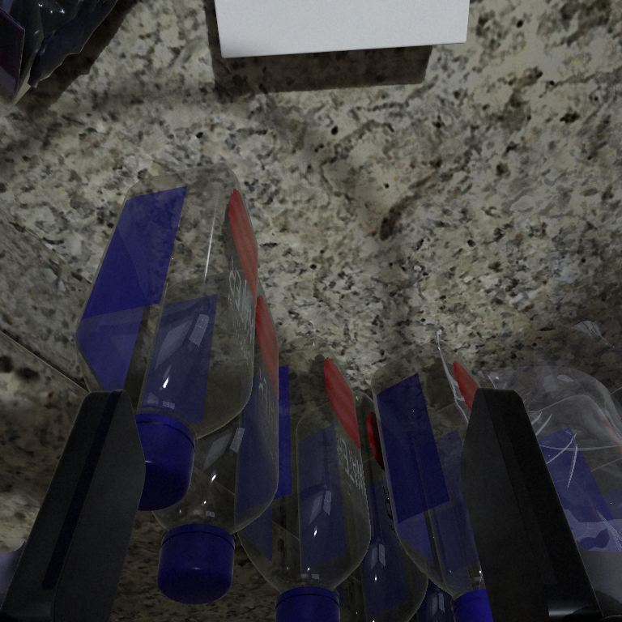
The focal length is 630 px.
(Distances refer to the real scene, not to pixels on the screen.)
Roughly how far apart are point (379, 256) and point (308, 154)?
78mm

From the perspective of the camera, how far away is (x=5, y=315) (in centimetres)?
30.7

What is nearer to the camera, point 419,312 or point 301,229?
point 301,229

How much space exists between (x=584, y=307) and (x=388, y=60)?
0.211m

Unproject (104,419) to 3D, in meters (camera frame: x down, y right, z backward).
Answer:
(0.016, -0.031, -0.092)

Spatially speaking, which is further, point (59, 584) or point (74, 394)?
point (74, 394)

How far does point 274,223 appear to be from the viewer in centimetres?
35.6

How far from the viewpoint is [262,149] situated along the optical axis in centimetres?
32.8

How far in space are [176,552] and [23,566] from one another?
18.7 cm

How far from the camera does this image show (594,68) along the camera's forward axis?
1.014 ft

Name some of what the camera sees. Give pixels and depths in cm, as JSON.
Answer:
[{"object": "blue capped water bottle", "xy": [165, 265], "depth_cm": 25.5}]

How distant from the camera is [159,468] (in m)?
0.202

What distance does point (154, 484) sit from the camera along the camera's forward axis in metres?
0.207

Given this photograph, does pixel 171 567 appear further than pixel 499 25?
No

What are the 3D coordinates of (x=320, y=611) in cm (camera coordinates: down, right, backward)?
(13.7, 0.4, -28.5)

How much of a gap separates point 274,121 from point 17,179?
0.461 feet

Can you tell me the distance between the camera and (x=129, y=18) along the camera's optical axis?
0.286 metres

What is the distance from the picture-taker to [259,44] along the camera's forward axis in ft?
0.823
